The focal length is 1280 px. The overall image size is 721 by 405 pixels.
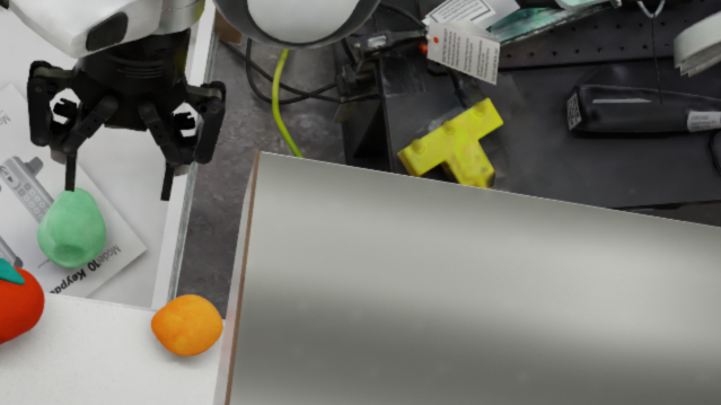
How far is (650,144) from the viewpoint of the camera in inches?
53.69

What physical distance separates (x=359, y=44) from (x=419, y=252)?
86.2 centimetres

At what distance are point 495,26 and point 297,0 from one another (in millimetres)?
638

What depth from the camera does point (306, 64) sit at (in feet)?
6.96

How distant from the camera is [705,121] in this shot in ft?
4.42

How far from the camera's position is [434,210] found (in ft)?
1.58

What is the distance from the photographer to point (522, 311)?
44.9 centimetres

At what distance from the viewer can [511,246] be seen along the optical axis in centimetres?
47.5

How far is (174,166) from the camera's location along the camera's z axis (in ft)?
3.12

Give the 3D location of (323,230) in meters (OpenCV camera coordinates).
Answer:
(-0.013, 0.010, 0.461)

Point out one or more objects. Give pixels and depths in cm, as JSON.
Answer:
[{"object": "orange plush fruit", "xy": [194, 315], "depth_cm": 106.4}, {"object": "yellow power splitter", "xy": [466, 161], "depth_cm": 129.0}, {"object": "green lumpy toy", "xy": [84, 237], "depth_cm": 120.7}]

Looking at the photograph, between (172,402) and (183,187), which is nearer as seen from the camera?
(172,402)

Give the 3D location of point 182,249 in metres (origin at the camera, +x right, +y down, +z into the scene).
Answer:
(-0.178, 0.047, 1.273)

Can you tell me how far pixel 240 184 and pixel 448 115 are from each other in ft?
2.54

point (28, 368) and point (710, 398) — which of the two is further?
point (28, 368)

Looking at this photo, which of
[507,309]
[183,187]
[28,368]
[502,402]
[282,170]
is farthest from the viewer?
[183,187]

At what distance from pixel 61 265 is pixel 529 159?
490 millimetres

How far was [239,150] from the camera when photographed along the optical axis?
6.783ft
